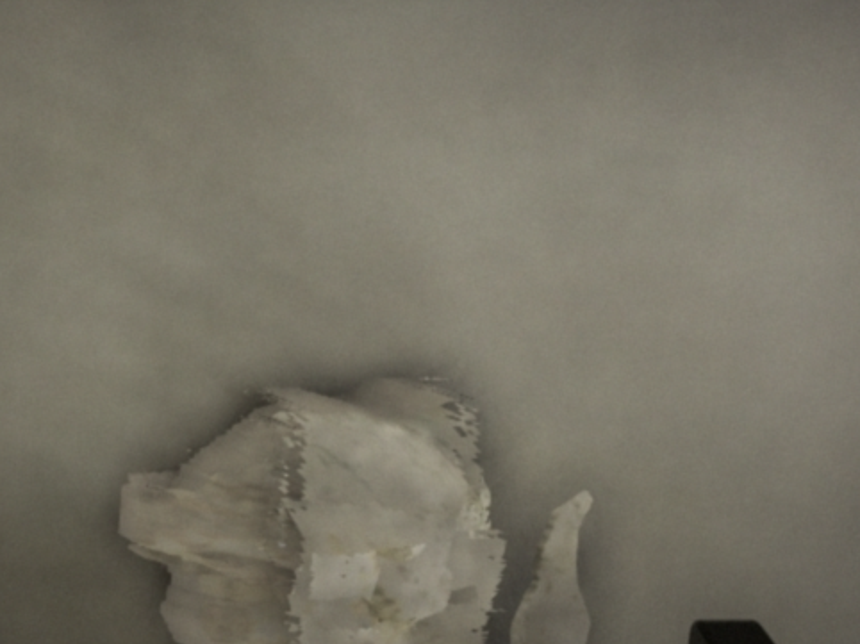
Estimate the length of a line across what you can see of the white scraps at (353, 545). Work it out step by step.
Real span ≈ 6.5 cm
Endpoints: (128, 545), (578, 545)
Apparent span = 578 - 128 = 450 px
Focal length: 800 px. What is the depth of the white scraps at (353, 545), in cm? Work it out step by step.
Depth = focal length × real span / apparent span = 800 × 6.5 / 450 = 11.6 cm
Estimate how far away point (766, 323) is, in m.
0.120
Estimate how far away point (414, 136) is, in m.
0.116
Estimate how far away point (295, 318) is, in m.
0.120
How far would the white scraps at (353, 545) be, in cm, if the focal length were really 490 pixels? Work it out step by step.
Depth = focal length × real span / apparent span = 490 × 6.5 / 450 = 7.1 cm
